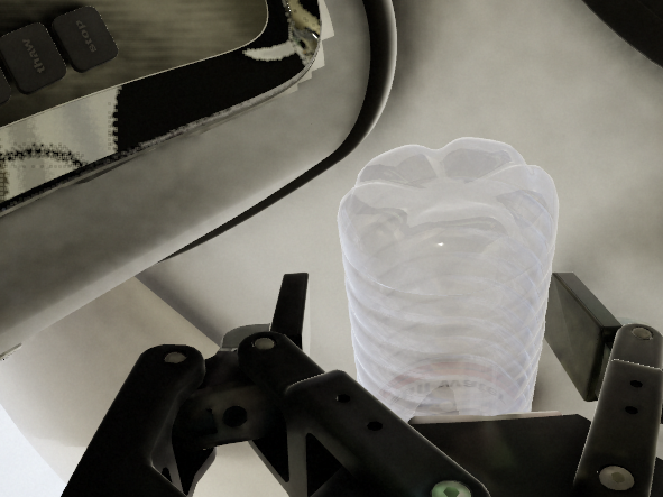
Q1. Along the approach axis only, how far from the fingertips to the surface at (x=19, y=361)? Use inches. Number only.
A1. 3.6

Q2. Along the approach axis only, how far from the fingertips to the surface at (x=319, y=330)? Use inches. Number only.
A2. 3.1

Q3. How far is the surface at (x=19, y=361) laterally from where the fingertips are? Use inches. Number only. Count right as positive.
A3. -8.1

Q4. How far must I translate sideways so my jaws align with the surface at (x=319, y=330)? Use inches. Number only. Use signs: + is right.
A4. -1.4

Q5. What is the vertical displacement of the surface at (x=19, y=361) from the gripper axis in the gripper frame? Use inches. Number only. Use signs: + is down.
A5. +3.4

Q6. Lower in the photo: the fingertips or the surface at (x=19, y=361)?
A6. the surface at (x=19, y=361)

